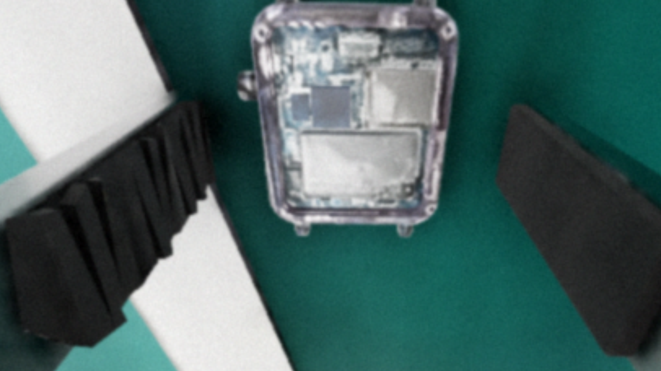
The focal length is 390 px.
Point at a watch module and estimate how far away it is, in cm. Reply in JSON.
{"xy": [363, 93], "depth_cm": 7.9}
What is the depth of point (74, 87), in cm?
8.2
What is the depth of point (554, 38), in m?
0.081
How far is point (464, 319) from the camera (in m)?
0.120
